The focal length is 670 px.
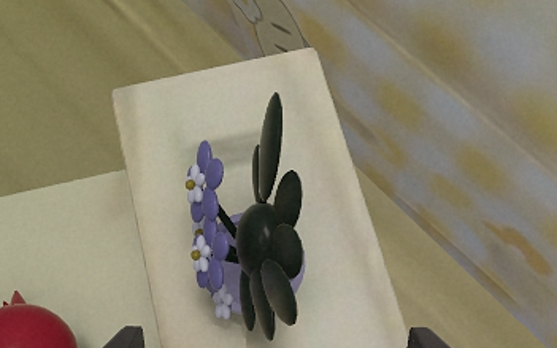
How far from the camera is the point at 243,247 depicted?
150mm

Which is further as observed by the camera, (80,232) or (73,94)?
(73,94)

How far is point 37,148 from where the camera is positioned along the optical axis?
1.228 feet

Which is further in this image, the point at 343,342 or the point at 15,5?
the point at 15,5

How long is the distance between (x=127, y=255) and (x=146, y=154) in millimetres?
62

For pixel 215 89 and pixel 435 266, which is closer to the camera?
pixel 215 89

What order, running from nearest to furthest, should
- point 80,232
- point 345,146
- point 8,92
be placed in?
point 345,146 < point 80,232 < point 8,92

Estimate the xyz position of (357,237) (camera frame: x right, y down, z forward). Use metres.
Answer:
(0.022, 0.018, 0.186)

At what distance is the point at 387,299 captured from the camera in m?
0.180

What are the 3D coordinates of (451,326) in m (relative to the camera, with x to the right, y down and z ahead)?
(0.089, 0.078, 0.344)

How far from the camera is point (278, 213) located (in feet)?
0.476

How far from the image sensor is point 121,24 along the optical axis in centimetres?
40.7

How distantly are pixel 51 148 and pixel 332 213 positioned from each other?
0.774 feet

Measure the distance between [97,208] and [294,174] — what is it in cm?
13.3

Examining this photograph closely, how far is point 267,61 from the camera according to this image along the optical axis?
207mm

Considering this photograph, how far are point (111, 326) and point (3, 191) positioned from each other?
167mm

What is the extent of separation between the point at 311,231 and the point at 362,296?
0.023 m

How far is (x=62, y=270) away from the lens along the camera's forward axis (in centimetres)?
23.8

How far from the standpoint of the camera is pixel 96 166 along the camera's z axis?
0.371 meters

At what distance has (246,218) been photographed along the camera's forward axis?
0.494 feet

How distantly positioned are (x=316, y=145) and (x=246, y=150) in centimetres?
2.0

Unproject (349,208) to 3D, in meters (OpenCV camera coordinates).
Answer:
(0.020, 0.010, 0.189)

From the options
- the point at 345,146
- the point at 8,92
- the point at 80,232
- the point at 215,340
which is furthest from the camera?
the point at 8,92
